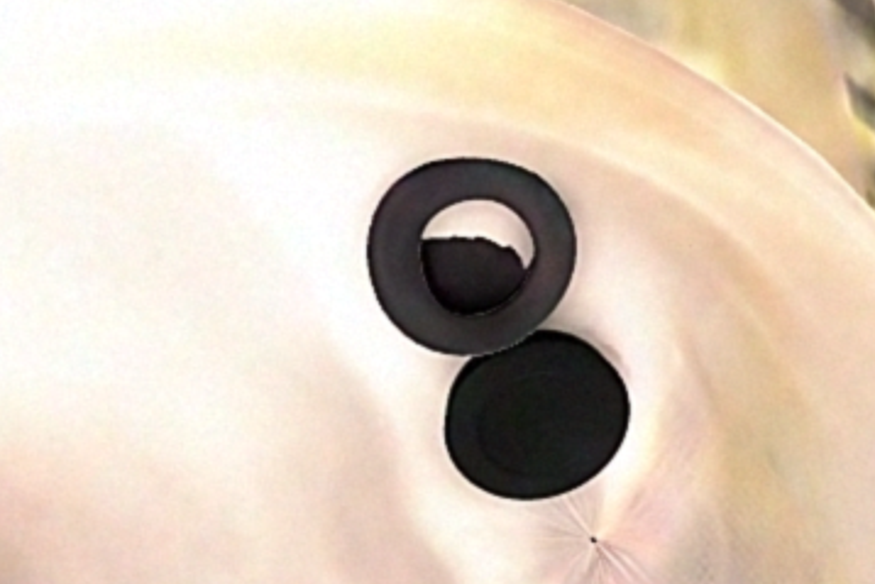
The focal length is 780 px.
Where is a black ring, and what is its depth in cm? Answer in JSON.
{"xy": [428, 289], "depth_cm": 34.5}
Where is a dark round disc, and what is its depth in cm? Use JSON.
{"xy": [556, 411], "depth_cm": 37.5}
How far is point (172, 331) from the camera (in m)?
0.32
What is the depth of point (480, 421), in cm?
37.6
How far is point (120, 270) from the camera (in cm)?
31.4
